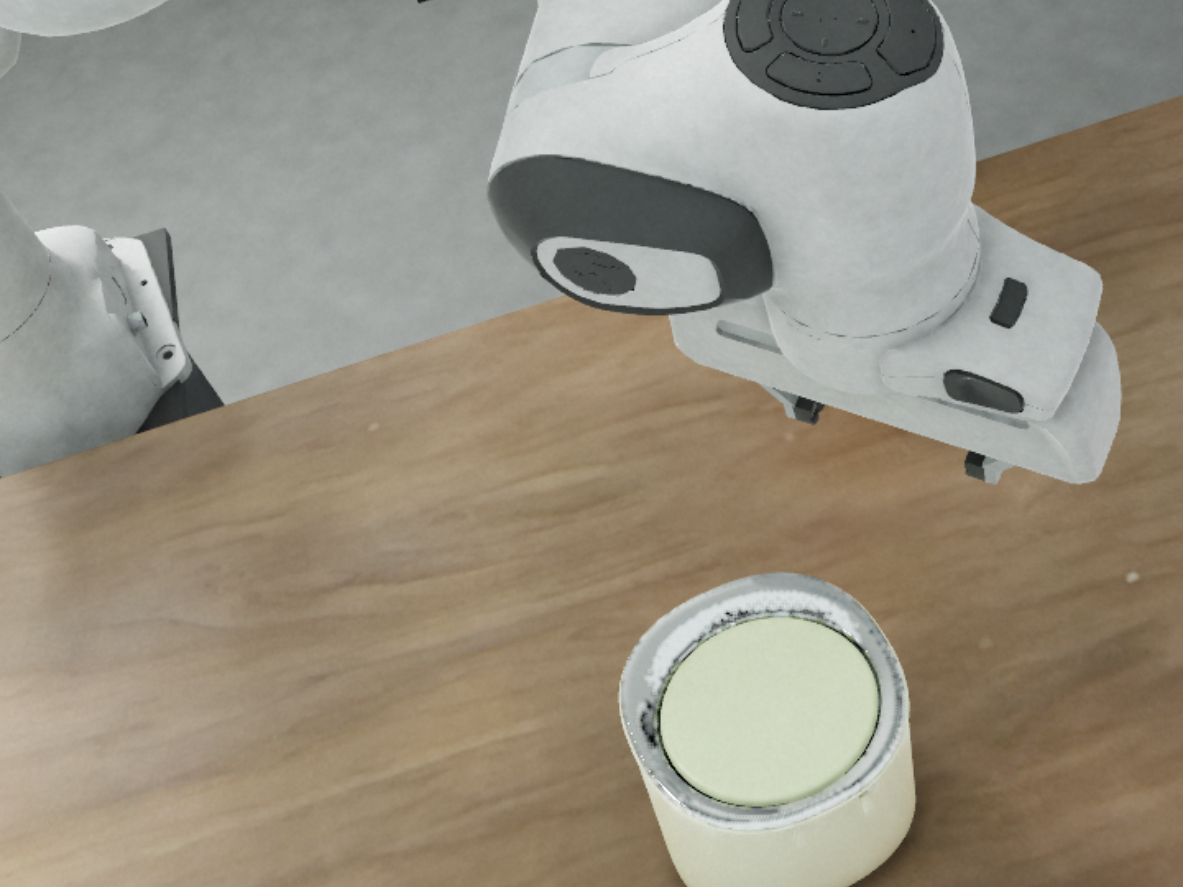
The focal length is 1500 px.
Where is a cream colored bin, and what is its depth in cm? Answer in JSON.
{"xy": [751, 672], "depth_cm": 64.7}
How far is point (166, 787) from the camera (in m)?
0.83
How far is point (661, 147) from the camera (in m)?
0.52
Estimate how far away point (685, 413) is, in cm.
91.5
